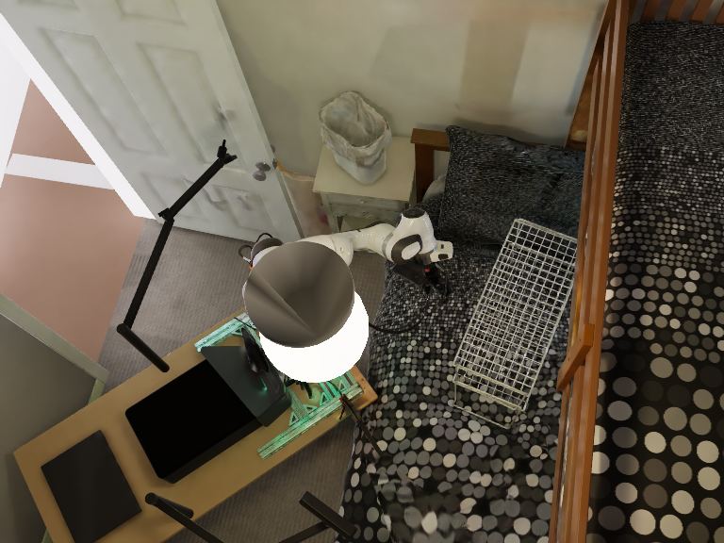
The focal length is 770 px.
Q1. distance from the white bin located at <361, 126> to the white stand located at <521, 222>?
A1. around 0.85 meters

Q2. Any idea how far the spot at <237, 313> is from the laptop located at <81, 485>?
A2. around 0.81 meters

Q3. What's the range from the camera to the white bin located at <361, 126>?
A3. around 3.07 meters

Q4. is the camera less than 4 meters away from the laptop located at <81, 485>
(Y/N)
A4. Y

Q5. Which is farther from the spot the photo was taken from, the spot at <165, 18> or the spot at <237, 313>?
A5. the spot at <237, 313>

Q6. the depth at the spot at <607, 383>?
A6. around 1.75 meters

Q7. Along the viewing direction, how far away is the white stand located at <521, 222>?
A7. around 2.55 meters

